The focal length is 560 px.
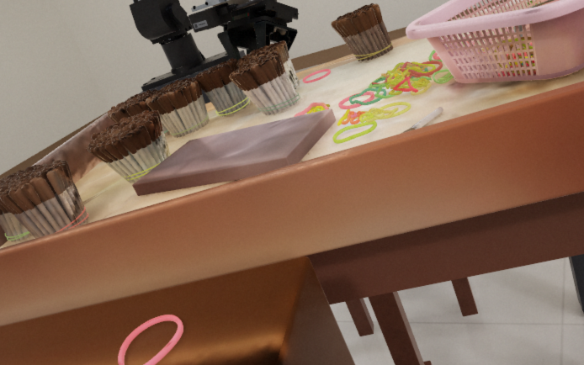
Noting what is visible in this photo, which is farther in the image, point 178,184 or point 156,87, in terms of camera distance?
point 156,87

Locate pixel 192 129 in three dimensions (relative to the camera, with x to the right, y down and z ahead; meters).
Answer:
(-0.124, -0.067, 0.700)

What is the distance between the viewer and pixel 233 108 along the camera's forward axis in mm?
707

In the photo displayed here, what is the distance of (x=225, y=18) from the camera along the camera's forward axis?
71.8 centimetres

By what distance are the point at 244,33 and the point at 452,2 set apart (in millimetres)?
356

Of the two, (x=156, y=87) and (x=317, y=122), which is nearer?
(x=317, y=122)

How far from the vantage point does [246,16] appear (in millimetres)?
744

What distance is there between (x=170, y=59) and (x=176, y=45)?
1.23 inches

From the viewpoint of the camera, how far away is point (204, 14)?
2.306ft

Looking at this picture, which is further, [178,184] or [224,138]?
[224,138]

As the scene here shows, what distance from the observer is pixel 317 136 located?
1.610 ft

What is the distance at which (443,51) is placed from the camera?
1.555ft

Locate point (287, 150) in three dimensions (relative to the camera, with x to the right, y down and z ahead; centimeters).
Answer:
(-0.4, -2.7, 45.9)

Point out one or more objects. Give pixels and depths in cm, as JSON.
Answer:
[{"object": "flat rectangular slab", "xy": [248, 142], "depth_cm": 52.2}, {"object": "pink basket", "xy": [560, 20], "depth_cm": 38.7}]

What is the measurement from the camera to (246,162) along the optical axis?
46.9 centimetres

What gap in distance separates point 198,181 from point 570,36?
31.8 cm

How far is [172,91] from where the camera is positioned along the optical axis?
2.218 ft

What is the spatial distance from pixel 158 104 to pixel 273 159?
11.06 inches
